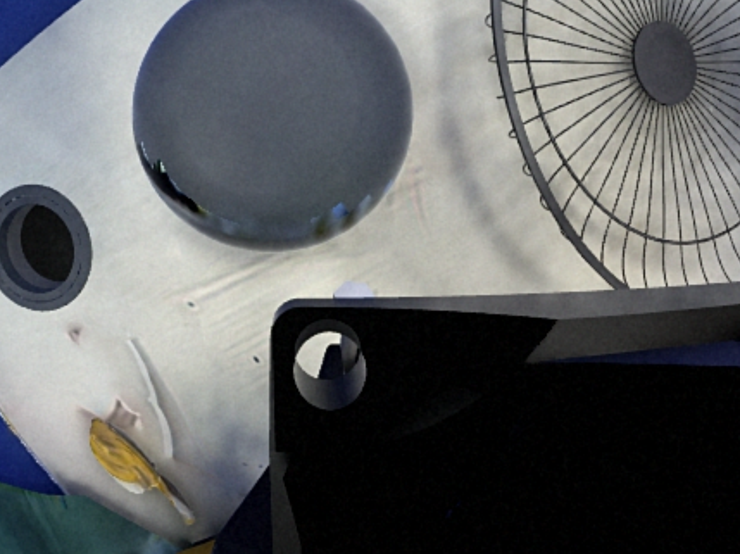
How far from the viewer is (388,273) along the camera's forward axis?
0.297 metres

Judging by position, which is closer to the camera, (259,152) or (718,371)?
(718,371)

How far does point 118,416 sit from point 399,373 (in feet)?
1.079

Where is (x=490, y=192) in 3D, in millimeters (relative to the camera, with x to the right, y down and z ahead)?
(69, -47, 295)

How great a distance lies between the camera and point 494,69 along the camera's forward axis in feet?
0.915

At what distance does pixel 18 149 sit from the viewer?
0.830 feet

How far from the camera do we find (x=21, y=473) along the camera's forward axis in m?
0.276

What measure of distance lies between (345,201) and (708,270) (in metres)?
0.296

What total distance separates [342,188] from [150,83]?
0.070 meters

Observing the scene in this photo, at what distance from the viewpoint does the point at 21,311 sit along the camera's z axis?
27.5 centimetres

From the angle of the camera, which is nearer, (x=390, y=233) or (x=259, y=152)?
(x=259, y=152)

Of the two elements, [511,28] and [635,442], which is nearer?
[635,442]

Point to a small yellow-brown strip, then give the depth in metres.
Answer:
[109, 453], 0.281 metres

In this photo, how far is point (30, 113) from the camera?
0.249 meters

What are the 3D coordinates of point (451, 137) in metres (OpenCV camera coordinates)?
(0.045, -0.076, 0.284)

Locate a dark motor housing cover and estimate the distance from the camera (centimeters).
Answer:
(230, 144), 15.3 centimeters

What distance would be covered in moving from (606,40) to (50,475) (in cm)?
45.4

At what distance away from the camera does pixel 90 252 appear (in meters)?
0.272

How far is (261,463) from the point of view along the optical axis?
1.036 ft
